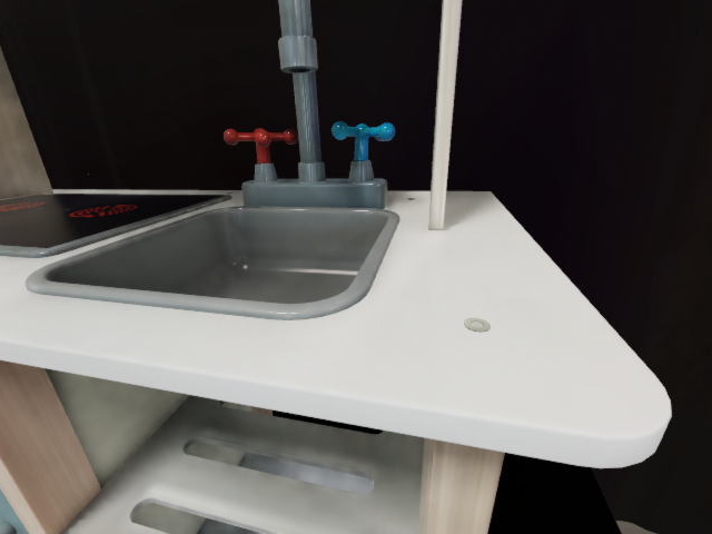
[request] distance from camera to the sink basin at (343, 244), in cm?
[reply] about 26.9 cm
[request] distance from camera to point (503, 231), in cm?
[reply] about 20.0 cm
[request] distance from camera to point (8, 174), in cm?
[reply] about 37.6 cm
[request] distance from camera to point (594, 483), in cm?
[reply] about 43.6 cm
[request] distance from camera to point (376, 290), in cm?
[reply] about 12.9 cm
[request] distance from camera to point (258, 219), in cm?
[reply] about 28.0 cm
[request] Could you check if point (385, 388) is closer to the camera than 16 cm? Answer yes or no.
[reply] yes
